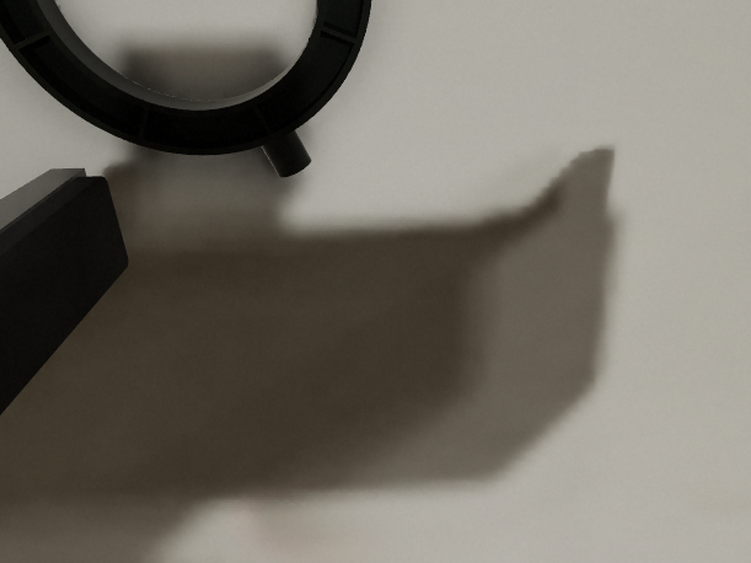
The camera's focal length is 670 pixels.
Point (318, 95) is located 4.8 centimeters from the end effector's fingertips.
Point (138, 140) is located 6.4 centimeters from the end effector's fingertips.
